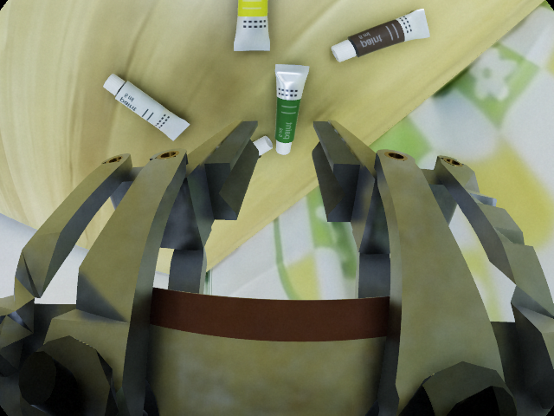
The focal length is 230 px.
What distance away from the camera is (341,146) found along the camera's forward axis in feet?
0.244

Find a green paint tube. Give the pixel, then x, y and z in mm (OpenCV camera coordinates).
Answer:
(286,81), at (6, -73, 121)

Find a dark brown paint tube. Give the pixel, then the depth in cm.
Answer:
(407, 29), 8.9 cm

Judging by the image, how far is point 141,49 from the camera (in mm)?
98

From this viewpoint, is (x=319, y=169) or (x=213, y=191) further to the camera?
(x=319, y=169)

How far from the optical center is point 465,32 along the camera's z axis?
3.47 inches

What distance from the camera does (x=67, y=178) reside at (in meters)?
0.167

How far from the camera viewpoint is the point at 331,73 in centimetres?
12.5

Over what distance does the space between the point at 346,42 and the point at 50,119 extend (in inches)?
8.66

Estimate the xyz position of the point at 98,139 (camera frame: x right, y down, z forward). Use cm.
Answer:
(-14.1, -5.4, 14.2)

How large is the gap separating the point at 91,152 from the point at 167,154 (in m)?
0.163

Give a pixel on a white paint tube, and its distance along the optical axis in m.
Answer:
[139,97], 0.115 m

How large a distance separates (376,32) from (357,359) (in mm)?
140

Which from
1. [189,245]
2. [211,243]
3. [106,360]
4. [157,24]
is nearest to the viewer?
[106,360]

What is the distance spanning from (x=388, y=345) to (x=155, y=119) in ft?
0.515

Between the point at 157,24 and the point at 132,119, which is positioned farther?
the point at 132,119

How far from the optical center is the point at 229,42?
0.106m

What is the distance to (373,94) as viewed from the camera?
0.447 feet

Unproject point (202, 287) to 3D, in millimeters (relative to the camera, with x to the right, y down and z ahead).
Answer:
(-19, 20, 55)

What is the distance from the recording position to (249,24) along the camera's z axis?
3.57 inches
